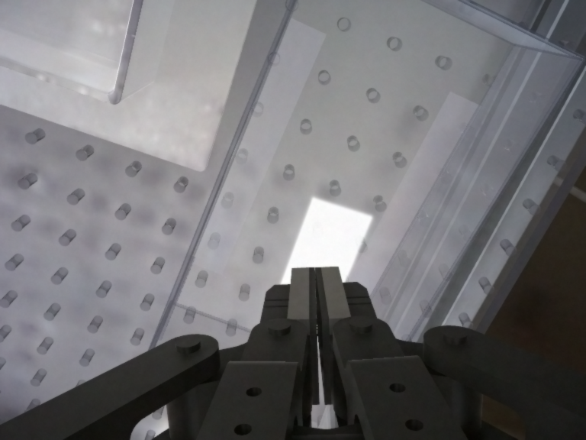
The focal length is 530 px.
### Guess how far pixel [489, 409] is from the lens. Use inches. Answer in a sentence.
Pixel [489, 409] has a depth from the camera of 51.1 inches.

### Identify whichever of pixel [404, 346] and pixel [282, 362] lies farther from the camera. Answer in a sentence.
Between pixel [282, 362] and pixel [404, 346], the one that lies farther from the camera is pixel [404, 346].

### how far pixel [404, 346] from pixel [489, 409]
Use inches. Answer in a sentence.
From pixel [404, 346] to pixel [489, 409] it is 52.9 inches.

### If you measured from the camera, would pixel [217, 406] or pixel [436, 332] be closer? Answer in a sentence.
Of pixel [217, 406] and pixel [436, 332], the shallower in depth is pixel [217, 406].

